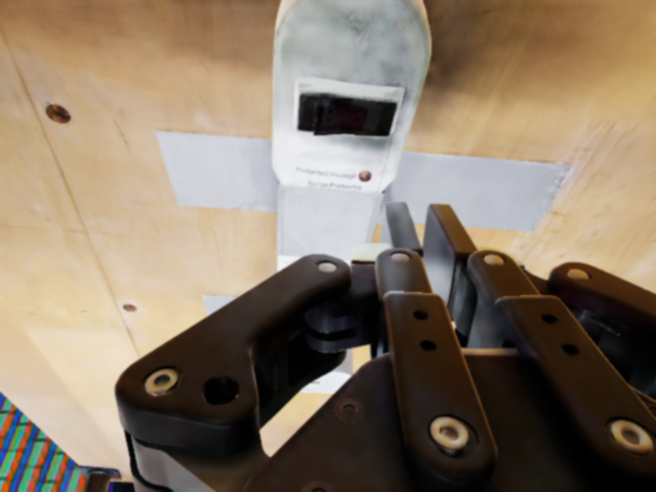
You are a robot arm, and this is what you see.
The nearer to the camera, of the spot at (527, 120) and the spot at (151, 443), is the spot at (151, 443).
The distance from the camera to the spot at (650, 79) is 0.189 m.
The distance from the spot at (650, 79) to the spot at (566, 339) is 0.155 m.
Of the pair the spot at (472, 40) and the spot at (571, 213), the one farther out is the spot at (571, 213).
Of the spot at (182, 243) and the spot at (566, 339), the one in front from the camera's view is the spot at (566, 339).
